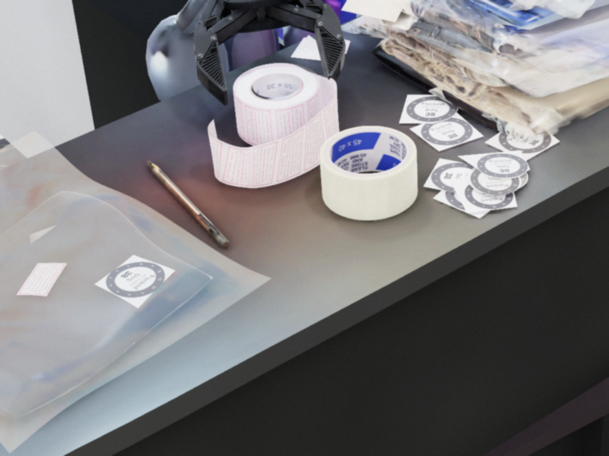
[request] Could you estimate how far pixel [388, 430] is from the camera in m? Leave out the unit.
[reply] 1.49
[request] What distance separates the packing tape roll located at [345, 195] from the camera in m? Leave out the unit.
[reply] 1.39
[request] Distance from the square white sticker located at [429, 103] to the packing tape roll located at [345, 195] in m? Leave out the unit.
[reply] 0.21
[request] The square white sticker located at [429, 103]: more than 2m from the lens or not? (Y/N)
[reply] N
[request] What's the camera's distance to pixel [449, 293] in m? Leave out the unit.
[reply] 1.45
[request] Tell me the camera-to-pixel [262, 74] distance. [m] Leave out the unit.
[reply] 1.53
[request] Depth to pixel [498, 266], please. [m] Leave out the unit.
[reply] 1.47
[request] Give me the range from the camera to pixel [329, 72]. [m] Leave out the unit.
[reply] 1.52
